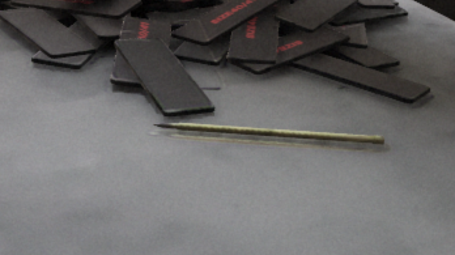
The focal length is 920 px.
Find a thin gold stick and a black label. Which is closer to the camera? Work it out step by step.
Thin gold stick: pixel (335, 137), depth ≈ 36.8 cm
Black label: pixel (242, 12), depth ≈ 47.5 cm
Comparison: 36.8 < 47.5
Answer: thin gold stick
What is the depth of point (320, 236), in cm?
30.3
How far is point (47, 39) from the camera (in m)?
0.431
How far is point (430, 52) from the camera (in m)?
0.488
